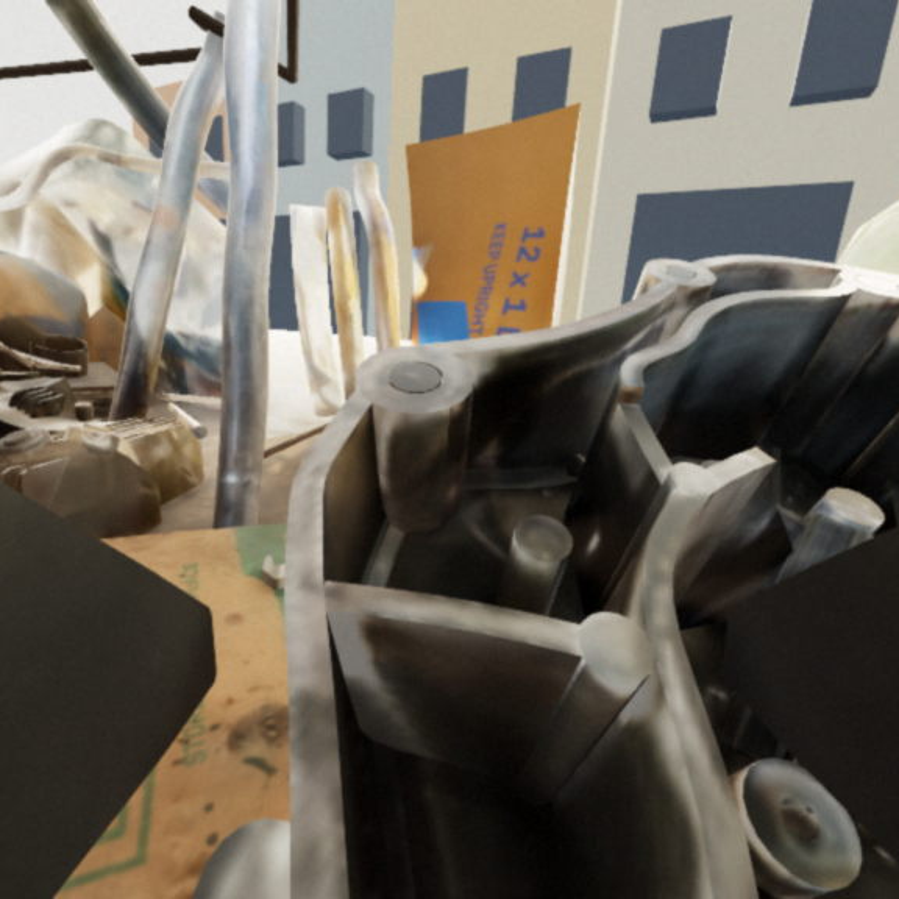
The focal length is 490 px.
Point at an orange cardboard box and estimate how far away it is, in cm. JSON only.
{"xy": [515, 275], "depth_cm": 75.1}
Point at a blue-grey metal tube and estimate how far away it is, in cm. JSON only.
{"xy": [245, 217], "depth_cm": 47.6}
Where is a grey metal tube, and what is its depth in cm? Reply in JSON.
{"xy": [133, 372], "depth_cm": 72.3}
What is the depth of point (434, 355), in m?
0.113
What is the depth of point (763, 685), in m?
0.063
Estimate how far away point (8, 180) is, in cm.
78.4
